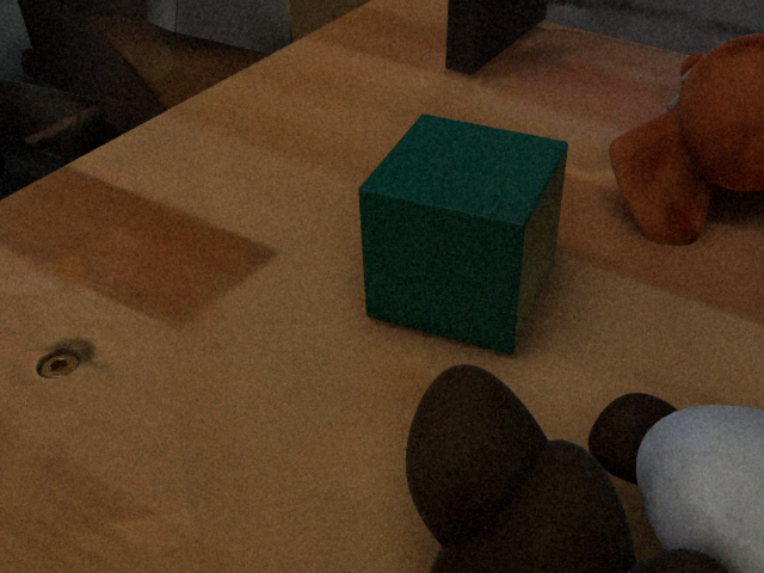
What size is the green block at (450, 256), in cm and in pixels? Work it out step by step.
True span ≈ 4.0 cm
Endpoints: (435, 335), (476, 124)
Span in the image = √((476 - 435)² + (335 - 124)²) = 215 px
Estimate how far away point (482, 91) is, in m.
0.235
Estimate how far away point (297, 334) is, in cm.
15.7
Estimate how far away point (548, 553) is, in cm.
8.4
